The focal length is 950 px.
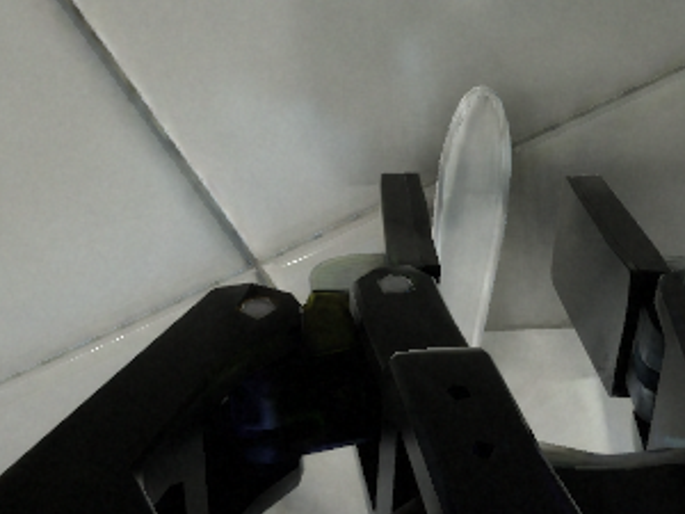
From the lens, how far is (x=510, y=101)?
0.561 feet

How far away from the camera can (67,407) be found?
21.1cm

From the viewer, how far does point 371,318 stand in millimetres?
118

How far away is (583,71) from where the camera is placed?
0.551 feet

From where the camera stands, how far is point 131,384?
10.6 cm

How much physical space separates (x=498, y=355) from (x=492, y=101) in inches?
2.37

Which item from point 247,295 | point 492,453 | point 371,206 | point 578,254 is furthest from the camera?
point 371,206

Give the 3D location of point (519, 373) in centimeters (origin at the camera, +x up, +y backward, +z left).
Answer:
(-2.5, -20.4, -3.8)

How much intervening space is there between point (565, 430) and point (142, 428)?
133 mm

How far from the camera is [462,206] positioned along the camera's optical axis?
0.18m

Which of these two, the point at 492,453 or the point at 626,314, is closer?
the point at 492,453

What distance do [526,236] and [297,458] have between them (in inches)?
3.07

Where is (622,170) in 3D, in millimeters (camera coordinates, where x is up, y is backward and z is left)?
(16, -180, -53)

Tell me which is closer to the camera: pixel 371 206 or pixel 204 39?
pixel 204 39

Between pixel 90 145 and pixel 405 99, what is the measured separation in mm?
58

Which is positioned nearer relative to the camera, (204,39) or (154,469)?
(154,469)

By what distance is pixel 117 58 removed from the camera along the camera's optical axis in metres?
0.17

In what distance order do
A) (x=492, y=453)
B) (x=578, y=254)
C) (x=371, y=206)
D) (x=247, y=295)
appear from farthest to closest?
(x=371, y=206)
(x=578, y=254)
(x=247, y=295)
(x=492, y=453)

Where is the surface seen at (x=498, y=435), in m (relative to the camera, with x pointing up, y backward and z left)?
(-0.017, -0.093, -0.015)

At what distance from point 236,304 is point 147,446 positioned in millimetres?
29

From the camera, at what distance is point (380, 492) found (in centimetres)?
11.5

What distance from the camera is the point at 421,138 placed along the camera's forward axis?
17.5cm

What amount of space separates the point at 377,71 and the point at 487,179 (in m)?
0.03
